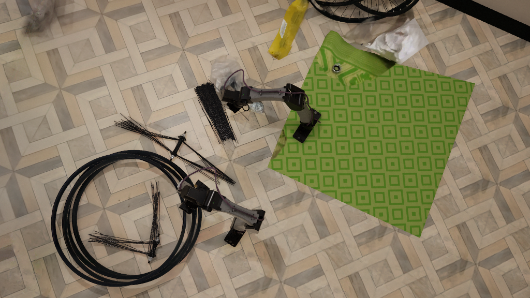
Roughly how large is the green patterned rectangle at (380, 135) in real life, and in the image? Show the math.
Actual span: about 76.0 cm
Opposite edges: (320, 113), (447, 160)
Span in pixels = sqrt((447 - 320)^2 + (160 - 113)^2) = 135 px
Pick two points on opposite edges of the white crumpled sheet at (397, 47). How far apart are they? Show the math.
Actual span: about 18.9 cm
Opposite edges: (389, 32), (405, 59)
Span in pixels = sqrt((405 - 389)^2 + (59 - 32)^2) = 31 px
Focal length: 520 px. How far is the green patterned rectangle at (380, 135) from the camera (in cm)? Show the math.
Distance = focal length * actual span / span in pixels = 520 * 76.0 / 135 = 292.7 cm
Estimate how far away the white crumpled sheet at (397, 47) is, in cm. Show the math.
Distance = focal length * actual span / span in pixels = 520 * 18.9 / 31 = 317.0 cm
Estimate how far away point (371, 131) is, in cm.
288.2
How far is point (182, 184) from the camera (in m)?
2.265
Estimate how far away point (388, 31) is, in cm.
305.8
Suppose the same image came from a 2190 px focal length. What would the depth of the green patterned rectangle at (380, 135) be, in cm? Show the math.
Distance = focal length * actual span / span in pixels = 2190 * 76.0 / 135 = 1232.9 cm
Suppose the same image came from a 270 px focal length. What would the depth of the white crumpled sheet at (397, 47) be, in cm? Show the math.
Distance = focal length * actual span / span in pixels = 270 * 18.9 / 31 = 164.6 cm
